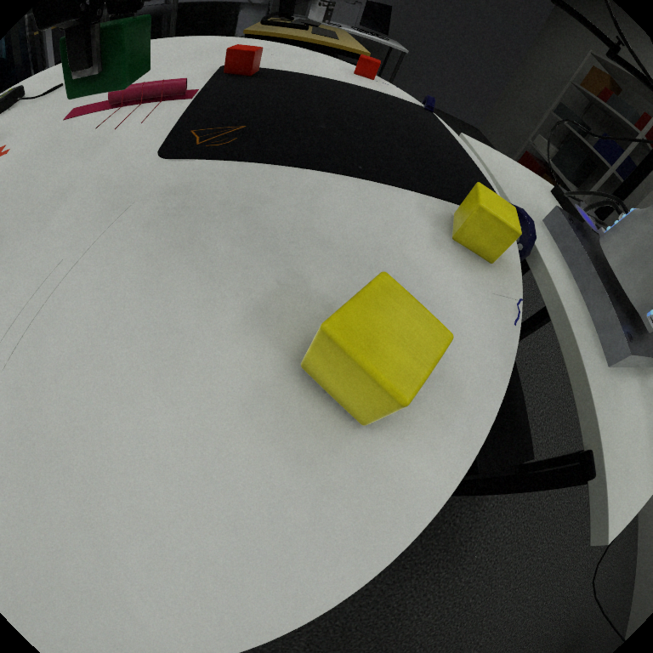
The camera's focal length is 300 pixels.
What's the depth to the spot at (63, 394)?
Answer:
~11.5 cm
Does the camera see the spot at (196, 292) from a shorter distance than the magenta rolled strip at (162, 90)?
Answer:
Yes
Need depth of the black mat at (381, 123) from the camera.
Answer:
~35.9 cm
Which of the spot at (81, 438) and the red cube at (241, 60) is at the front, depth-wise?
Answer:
The spot at (81, 438)
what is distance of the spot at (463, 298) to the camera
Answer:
~22.4 cm
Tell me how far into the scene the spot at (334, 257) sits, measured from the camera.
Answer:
~20.6 cm
